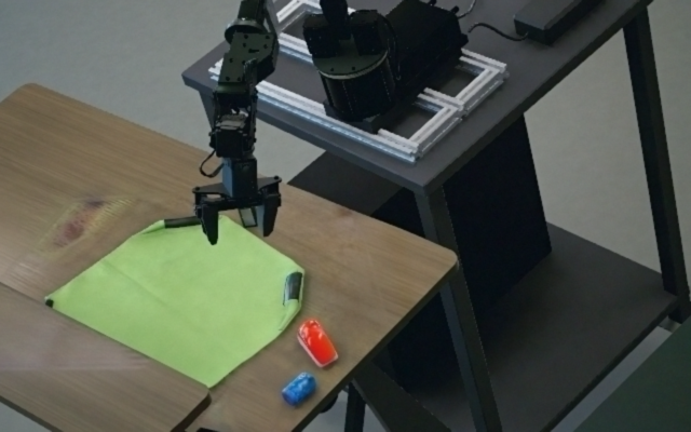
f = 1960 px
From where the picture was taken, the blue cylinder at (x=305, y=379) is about 2.18 metres away.
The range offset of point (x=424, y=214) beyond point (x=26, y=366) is 0.36 metres.
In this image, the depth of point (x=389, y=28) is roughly 2.45 metres.
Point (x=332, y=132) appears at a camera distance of 2.55 metres.
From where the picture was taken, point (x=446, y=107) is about 2.50 metres away.
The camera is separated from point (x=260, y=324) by 2.29 metres.
